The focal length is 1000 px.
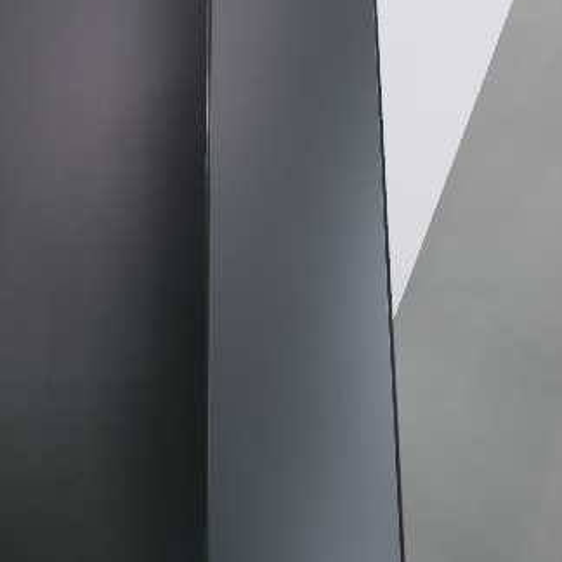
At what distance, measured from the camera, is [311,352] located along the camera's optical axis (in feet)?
0.248

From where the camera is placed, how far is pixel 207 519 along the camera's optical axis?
0.073 metres

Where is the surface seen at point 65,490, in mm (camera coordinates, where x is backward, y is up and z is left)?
(-105, -22, 22)

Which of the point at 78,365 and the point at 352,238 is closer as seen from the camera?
the point at 352,238

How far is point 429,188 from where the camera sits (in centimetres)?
27.3

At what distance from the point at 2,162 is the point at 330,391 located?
5.7 centimetres

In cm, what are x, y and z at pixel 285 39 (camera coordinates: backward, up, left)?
(-8.2, 2.0, 0.0)

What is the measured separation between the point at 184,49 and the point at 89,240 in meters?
0.026

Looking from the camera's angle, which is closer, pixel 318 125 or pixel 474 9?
pixel 318 125

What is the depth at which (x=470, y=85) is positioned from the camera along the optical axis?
28.0cm

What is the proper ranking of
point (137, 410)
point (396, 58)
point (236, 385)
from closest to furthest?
1. point (236, 385)
2. point (137, 410)
3. point (396, 58)

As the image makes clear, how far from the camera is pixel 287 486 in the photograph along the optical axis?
0.240 ft

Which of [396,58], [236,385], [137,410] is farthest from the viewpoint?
[396,58]

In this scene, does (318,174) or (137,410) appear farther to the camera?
(137,410)

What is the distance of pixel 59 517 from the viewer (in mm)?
104

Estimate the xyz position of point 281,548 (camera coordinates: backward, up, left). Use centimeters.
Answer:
(-7.2, -1.9, 0.0)

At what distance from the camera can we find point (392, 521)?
7.3 cm

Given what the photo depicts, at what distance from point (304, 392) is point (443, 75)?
22.1 centimetres

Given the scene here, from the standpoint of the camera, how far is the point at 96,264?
11.0 cm

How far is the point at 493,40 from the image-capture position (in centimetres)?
28.4

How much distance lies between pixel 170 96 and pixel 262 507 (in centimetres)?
5.8

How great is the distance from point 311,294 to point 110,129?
47 mm
